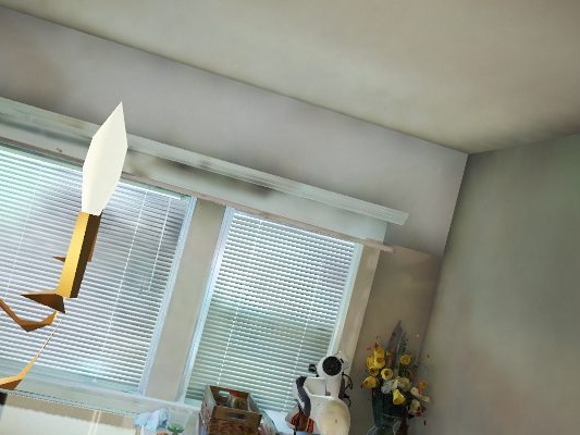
Depth-wise, which is further back, the flower vase at (391, 388) or pixel (542, 375)?
[A] pixel (542, 375)
[B] the flower vase at (391, 388)
[B] the flower vase at (391, 388)
what depth is the crumpled tissue at (162, 420) at
[A] 12.4 ft
[B] 8.6 ft
[C] 17.8 ft
[B] 8.6 ft
From this vantage point, how far off is the brown basket at (213, 412)?
[A] 4.2 ft
[B] 8.0 ft
[B] 8.0 ft
